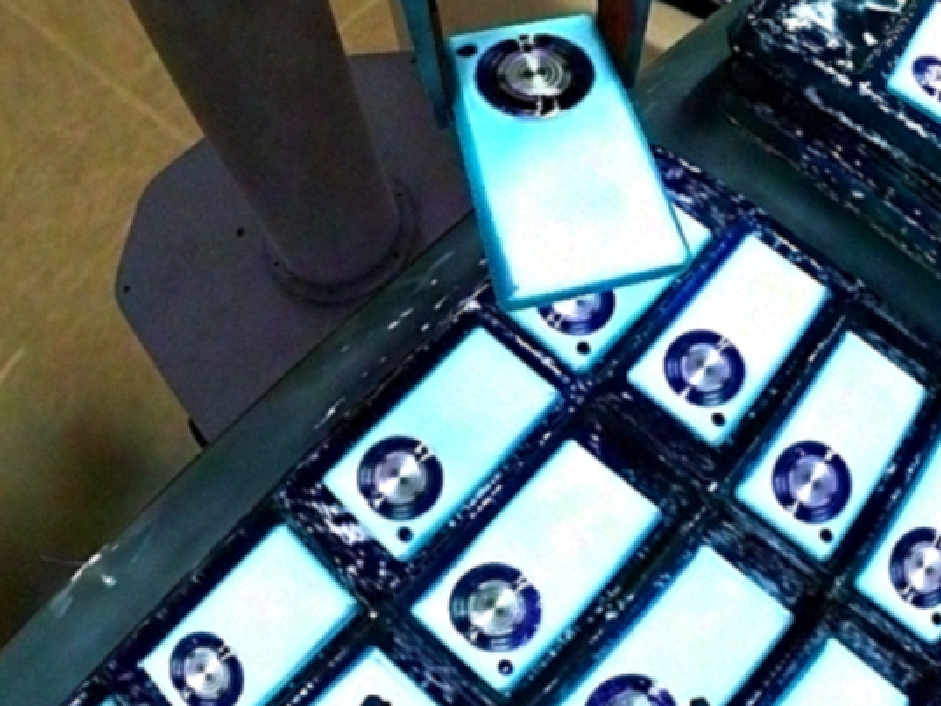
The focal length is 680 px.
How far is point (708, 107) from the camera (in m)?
0.41
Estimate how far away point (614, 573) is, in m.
0.27
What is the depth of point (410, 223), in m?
0.81
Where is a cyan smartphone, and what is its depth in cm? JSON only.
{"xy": [577, 155], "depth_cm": 19.9}
